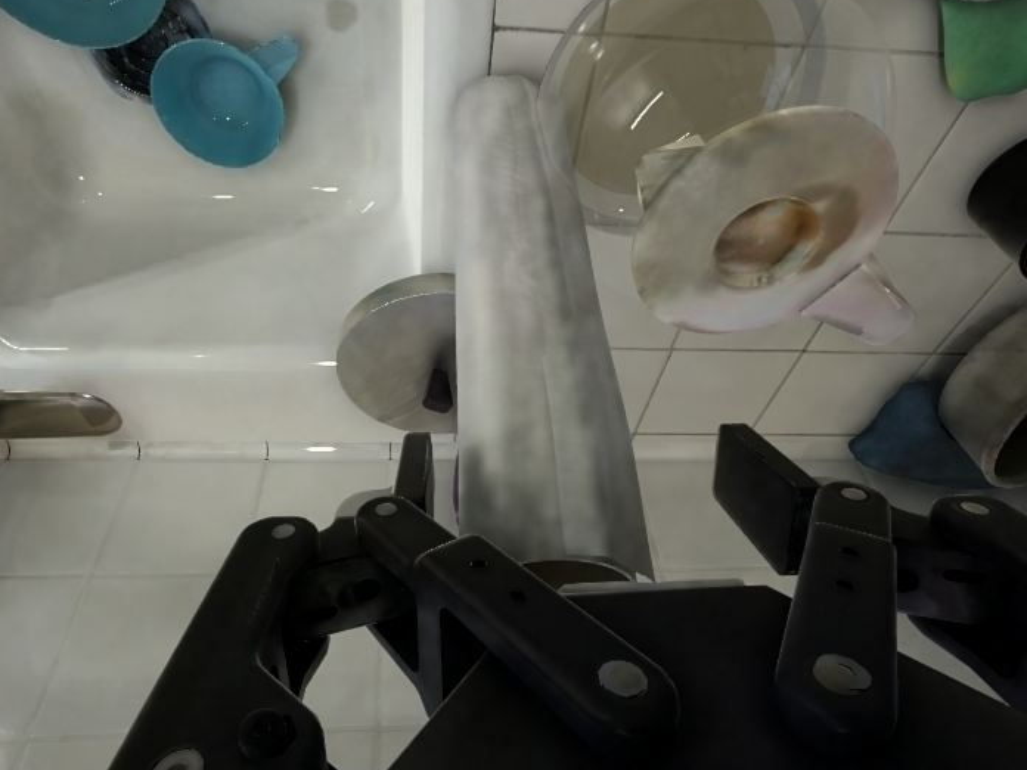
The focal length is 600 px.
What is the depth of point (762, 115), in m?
0.204
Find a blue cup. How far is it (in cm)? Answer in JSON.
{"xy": [223, 101], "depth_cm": 51.0}
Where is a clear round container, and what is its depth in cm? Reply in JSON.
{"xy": [782, 95], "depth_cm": 21.3}
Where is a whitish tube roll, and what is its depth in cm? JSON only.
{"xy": [509, 351], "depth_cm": 17.6}
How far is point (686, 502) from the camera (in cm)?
54.3
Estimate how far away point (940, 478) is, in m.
0.538
